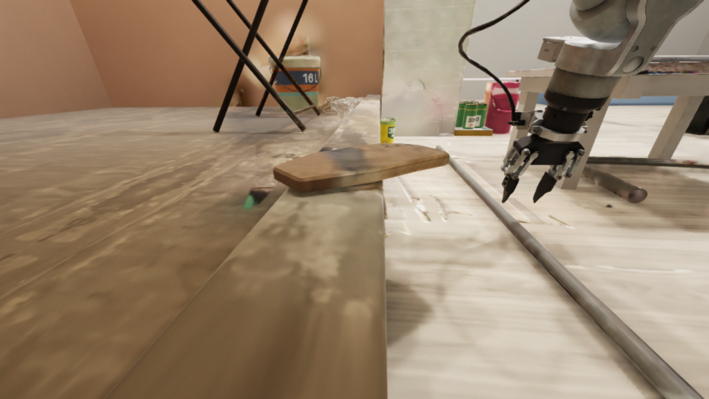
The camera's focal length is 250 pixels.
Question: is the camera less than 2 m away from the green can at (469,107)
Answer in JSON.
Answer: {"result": true}

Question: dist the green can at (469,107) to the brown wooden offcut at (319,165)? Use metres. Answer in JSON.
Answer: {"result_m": 1.202}

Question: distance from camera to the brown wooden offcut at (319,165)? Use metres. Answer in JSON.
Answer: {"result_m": 0.255}

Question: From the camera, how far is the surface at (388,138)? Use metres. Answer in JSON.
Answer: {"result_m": 0.922}

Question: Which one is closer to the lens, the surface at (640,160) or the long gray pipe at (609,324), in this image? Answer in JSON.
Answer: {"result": "long gray pipe at (609,324)"}

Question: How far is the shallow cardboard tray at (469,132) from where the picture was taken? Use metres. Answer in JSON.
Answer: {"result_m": 1.250}

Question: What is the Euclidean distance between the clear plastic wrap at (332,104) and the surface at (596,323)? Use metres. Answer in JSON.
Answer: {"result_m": 1.119}

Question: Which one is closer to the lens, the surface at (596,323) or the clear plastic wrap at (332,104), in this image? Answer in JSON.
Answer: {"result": "surface at (596,323)"}

